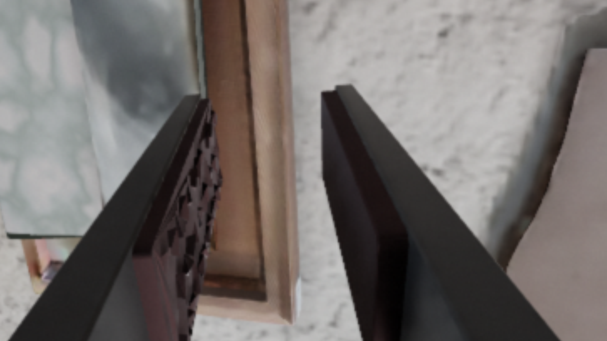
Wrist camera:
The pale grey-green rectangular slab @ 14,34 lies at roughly 18 cm from the camera.
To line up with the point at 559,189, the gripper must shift right.
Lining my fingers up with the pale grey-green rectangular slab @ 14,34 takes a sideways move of 10 cm to the left.
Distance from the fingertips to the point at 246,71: 8 cm.
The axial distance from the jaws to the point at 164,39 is 7 cm.
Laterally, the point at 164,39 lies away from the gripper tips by 4 cm to the left.
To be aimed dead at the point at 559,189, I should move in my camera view down.
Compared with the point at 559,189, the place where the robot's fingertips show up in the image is higher.
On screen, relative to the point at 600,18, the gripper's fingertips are lower.
